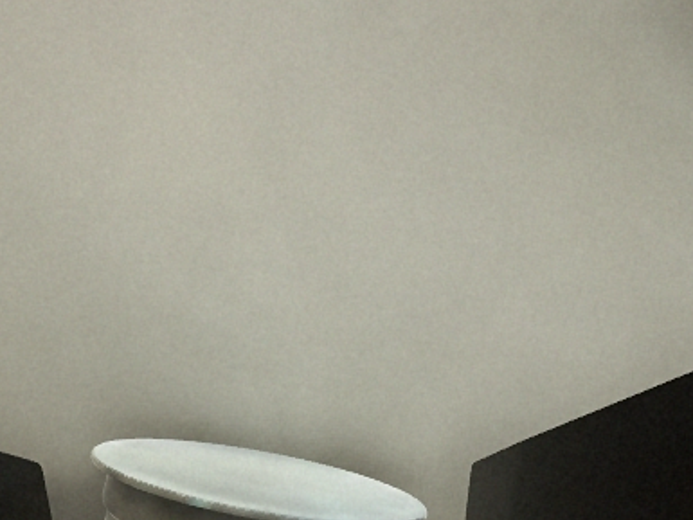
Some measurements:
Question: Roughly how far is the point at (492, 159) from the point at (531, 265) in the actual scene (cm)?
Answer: 3.2

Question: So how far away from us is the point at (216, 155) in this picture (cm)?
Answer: 12.0

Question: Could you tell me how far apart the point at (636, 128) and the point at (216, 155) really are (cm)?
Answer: 12.1

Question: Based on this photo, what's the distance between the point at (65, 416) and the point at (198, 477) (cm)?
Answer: 5.1

